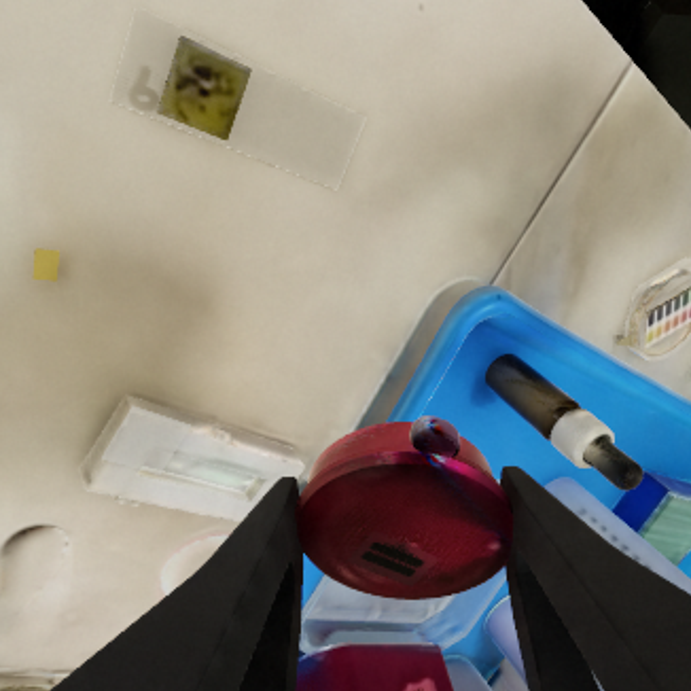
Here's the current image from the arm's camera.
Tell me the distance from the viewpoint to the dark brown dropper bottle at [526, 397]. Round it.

27 cm

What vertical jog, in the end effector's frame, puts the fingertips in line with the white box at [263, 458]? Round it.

down by 8 cm

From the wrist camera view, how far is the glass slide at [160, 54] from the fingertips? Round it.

14 cm

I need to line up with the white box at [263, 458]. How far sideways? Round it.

left by 5 cm

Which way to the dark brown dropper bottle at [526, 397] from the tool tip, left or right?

right

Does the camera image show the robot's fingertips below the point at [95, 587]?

no

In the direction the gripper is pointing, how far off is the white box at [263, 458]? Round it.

10 cm

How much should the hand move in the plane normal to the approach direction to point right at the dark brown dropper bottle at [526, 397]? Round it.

right by 6 cm, down by 7 cm

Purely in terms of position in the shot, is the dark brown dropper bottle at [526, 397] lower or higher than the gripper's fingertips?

higher

